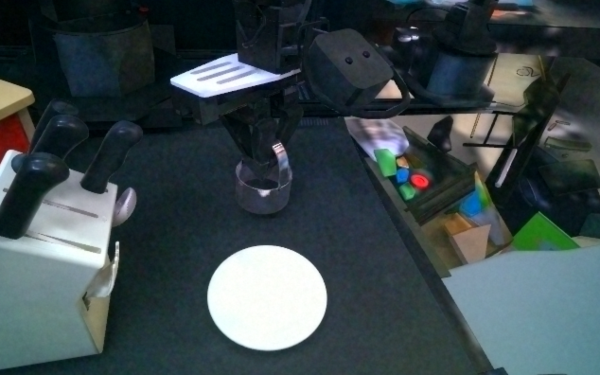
Report the depth value at the toy kitchen knife @ x=65, y=132. Measure in inches. Roughly is fine. -> 8 inches.
Assess if the silver biscuit cutter @ x=269, y=199 is at a larger distance from the camera than the spot at x=228, y=319. (Y/N) -> Y.
What is the distance between the camera and the white plate @ x=270, y=303? Measure in inches. Roughly is fine. -> 13 inches.
Is the spot at x=211, y=314 farther from the camera than the spot at x=3, y=186? (Y/N) -> Y.
So which is further, the spot at x=410, y=335 or the spot at x=296, y=142? -> The spot at x=296, y=142.
